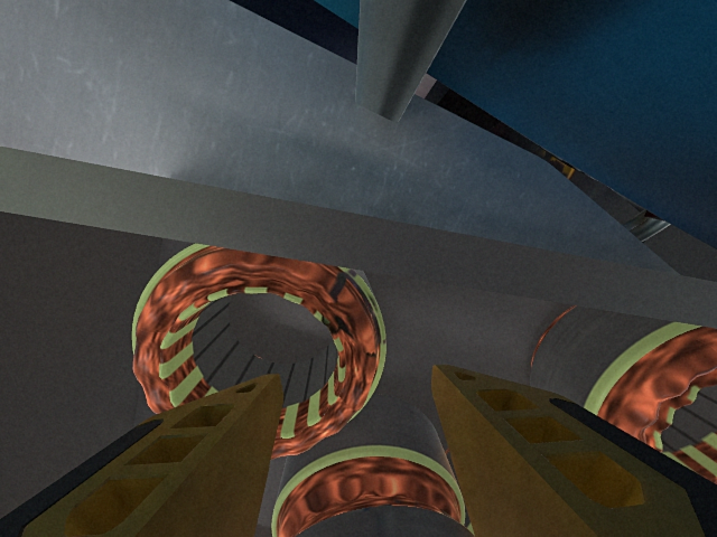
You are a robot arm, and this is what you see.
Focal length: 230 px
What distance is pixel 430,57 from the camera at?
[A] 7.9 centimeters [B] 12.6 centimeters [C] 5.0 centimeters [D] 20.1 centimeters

[A] 7.9 centimeters

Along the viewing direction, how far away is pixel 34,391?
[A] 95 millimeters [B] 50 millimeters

[A] 95 millimeters

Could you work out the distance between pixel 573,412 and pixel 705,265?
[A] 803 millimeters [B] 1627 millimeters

[B] 1627 millimeters

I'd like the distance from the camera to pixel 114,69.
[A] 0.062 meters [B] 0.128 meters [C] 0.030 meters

[B] 0.128 meters

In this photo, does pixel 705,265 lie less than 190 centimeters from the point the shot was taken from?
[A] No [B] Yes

[B] Yes

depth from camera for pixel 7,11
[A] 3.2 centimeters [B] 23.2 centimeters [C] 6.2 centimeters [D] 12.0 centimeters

[D] 12.0 centimeters

